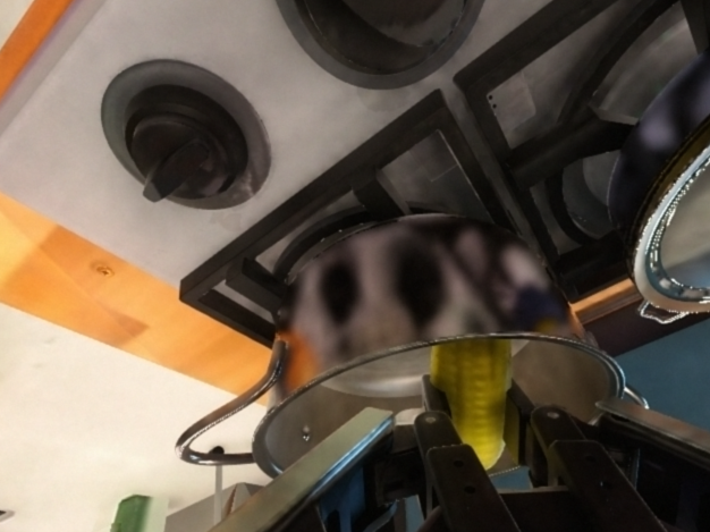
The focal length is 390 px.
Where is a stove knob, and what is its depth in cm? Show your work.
Pixel: (183, 146)
Opposite edges: (131, 158), (236, 123)
Span in pixels = √((236 - 131)² + (158 - 123)²) = 111 px
Real span ≈ 3.3 cm
Depth = focal length × real span / span in pixels = 390 × 3.3 / 111 = 11.6 cm
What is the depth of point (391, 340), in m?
0.097
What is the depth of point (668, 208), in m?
0.109
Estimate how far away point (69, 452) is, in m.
1.480
